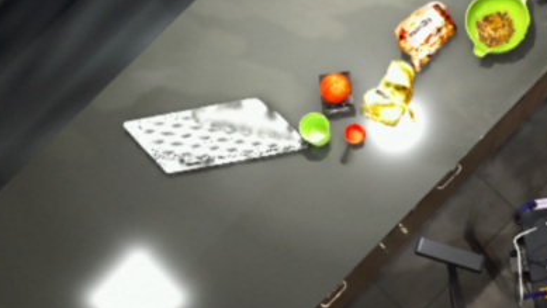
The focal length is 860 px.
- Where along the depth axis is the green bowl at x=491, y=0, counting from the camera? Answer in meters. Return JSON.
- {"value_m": 2.6}
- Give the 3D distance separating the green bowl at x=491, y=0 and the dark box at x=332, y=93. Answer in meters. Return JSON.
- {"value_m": 0.6}
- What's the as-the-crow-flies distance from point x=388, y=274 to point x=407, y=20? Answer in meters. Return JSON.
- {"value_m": 1.2}
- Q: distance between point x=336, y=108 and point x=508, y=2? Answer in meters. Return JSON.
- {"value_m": 0.6}
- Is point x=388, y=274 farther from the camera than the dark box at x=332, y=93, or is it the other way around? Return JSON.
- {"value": "point x=388, y=274"}
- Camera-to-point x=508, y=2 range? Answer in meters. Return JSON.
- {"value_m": 2.5}
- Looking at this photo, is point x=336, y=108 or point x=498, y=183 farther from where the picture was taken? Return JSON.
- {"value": "point x=498, y=183"}
